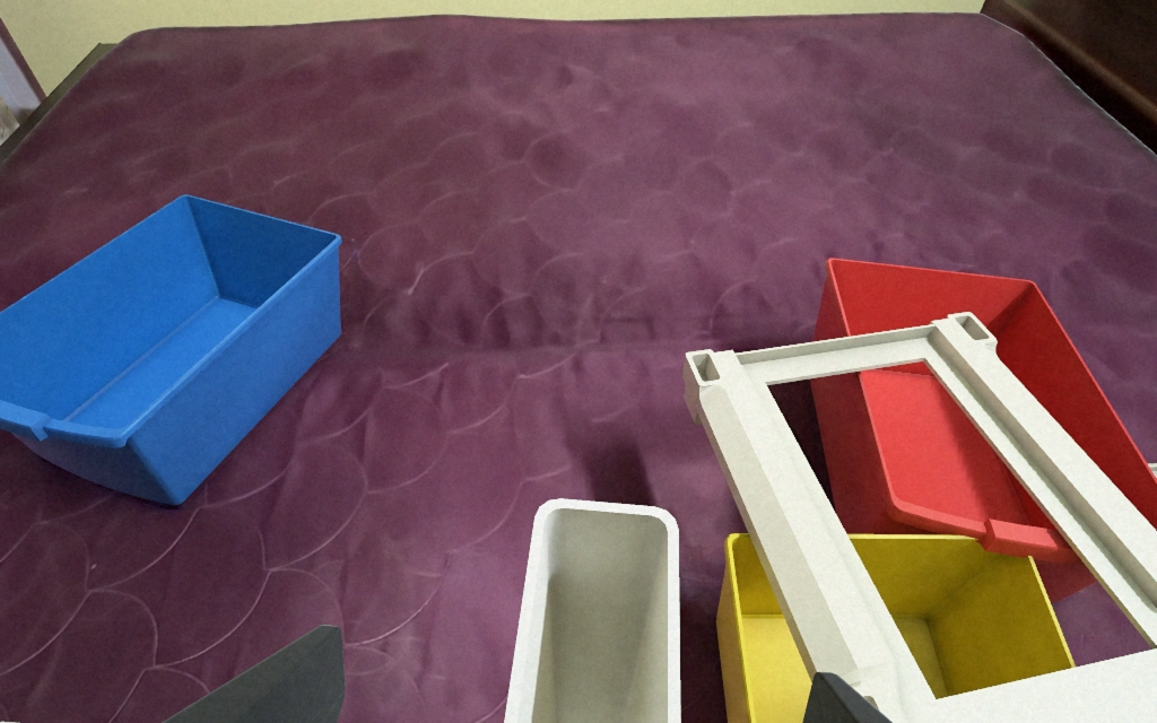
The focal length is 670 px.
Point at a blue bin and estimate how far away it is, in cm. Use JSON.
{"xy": [132, 328], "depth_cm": 81.6}
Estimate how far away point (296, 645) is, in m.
0.09
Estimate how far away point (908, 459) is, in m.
0.74
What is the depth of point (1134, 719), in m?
0.41
